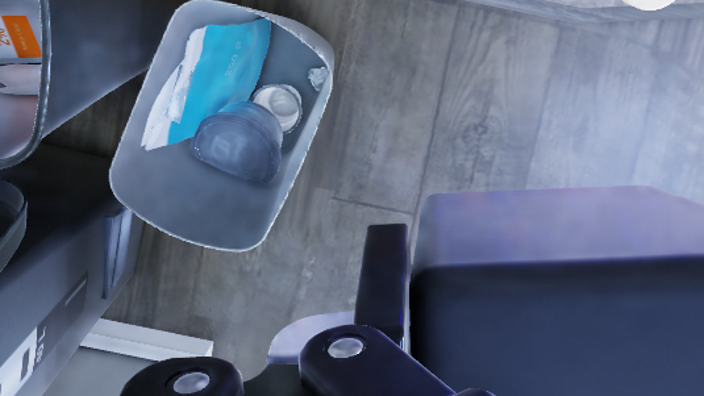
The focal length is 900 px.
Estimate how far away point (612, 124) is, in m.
1.345
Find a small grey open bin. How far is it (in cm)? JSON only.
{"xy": [221, 200], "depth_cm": 117.1}
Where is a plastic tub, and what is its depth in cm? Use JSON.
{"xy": [245, 132], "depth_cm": 119.3}
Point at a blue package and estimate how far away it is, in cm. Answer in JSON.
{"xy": [180, 109], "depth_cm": 111.2}
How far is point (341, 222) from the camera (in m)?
1.375
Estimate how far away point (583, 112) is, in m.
1.341
